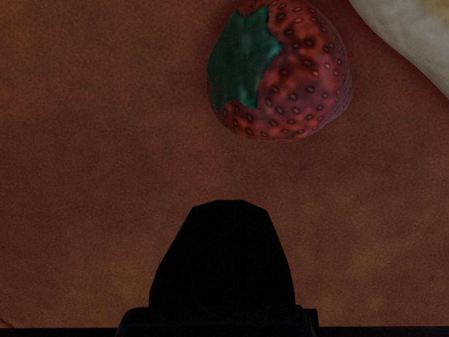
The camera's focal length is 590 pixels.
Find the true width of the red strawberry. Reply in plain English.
In reality, the red strawberry is 4.0 centimetres wide.

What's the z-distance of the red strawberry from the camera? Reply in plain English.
The camera sees the red strawberry at a depth of 14.9 centimetres.

